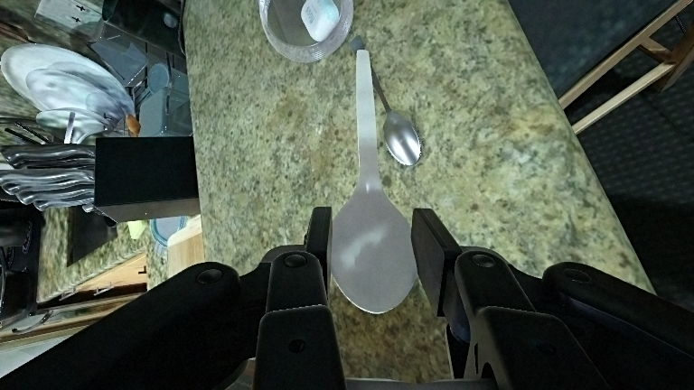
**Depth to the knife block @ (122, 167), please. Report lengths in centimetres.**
Seen from the camera, the knife block @ (122, 167) lies at a depth of 49.6 centimetres.

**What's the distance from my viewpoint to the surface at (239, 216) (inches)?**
In this image, the depth of the surface at (239, 216) is roughly 16.6 inches.

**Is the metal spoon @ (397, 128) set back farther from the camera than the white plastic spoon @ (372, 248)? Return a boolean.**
true

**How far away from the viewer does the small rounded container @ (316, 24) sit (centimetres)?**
In this image, the depth of the small rounded container @ (316, 24) is roughly 33.6 centimetres.

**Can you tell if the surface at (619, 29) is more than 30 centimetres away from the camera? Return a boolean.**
true

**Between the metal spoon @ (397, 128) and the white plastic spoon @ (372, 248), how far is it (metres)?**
Between the white plastic spoon @ (372, 248) and the metal spoon @ (397, 128), the distance is 0.185 metres.

